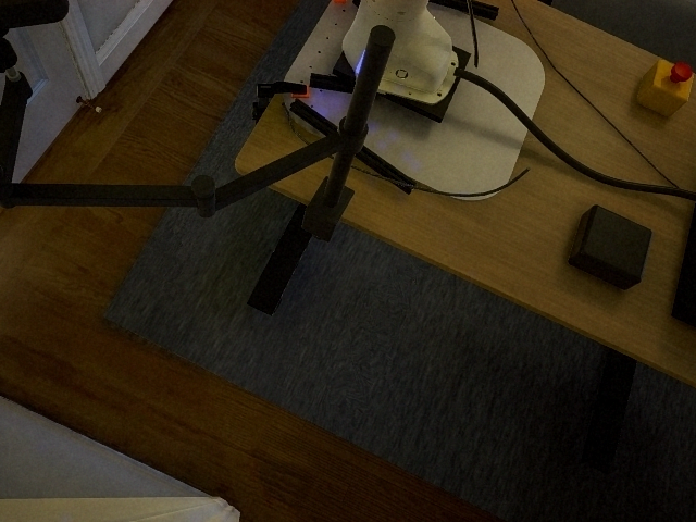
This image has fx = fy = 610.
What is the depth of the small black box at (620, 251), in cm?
102.7
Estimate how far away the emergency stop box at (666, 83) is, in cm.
119.6
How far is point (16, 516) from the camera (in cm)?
14.8
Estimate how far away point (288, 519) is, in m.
1.609
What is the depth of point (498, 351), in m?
1.865
